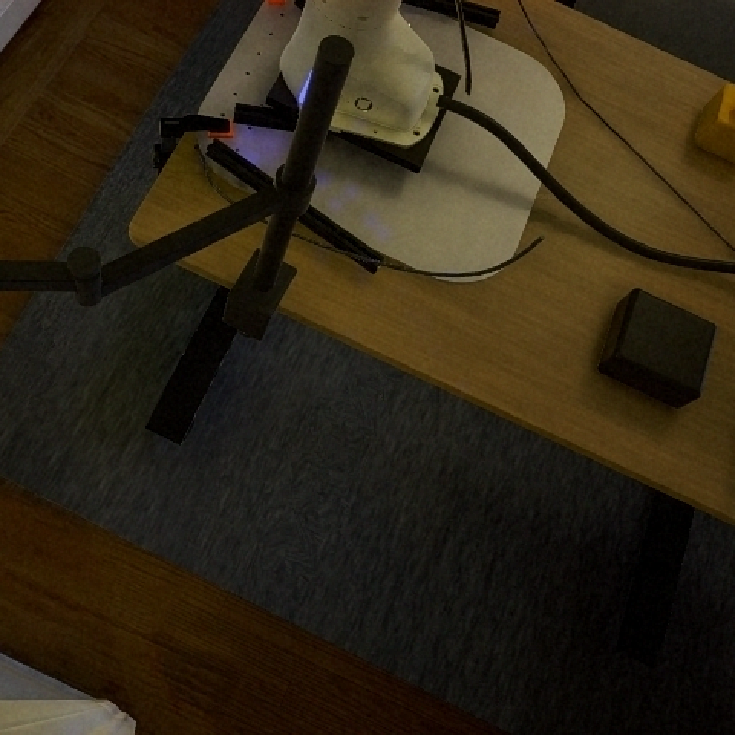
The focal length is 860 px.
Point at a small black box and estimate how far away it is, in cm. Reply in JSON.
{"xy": [642, 356], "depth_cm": 106.3}
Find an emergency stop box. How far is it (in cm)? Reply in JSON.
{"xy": [726, 127], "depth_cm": 121.8}
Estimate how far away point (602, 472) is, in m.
1.924
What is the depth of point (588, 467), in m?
1.922
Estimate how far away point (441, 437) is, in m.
1.892
